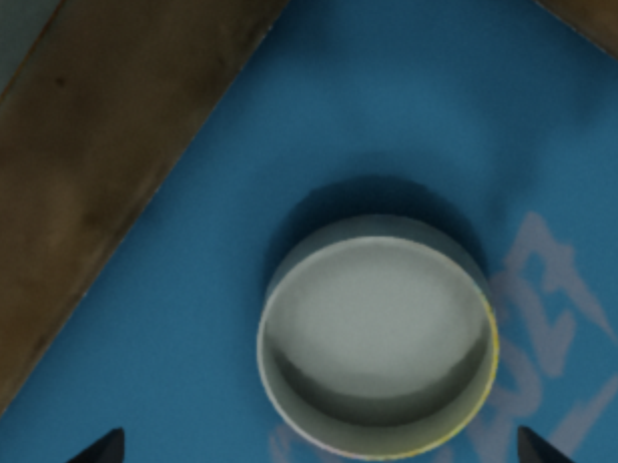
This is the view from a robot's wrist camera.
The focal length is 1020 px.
Input: you need to point at the surface at (101, 79) - up or down in your camera picture?
[A] up [B] down
Output: [A] up
Input: How much lateral travel brings the tool tip in line with the surface at (101, 79)?
[A] 5.0 cm right [B] 5.0 cm left
Output: [B] 5.0 cm left
Input: If I wanted my jaws lined up with the surface at (67, 21), how far would I slide sideways?
[A] 5.7 cm right [B] 5.7 cm left
Output: [B] 5.7 cm left
